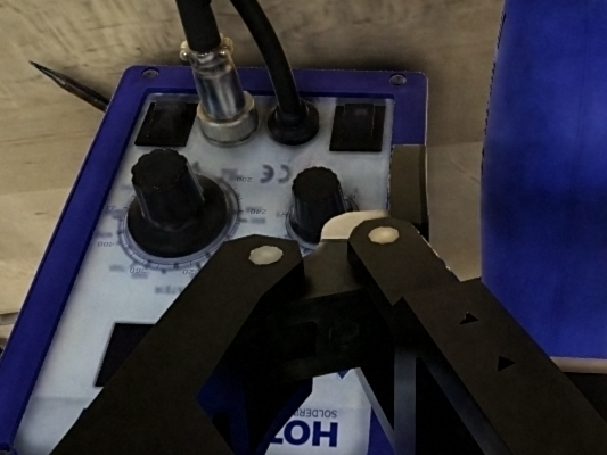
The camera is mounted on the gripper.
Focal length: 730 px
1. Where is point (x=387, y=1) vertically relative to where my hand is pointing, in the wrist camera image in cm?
up by 2.5
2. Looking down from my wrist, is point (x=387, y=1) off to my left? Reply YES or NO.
YES
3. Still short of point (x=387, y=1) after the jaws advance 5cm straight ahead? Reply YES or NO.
YES
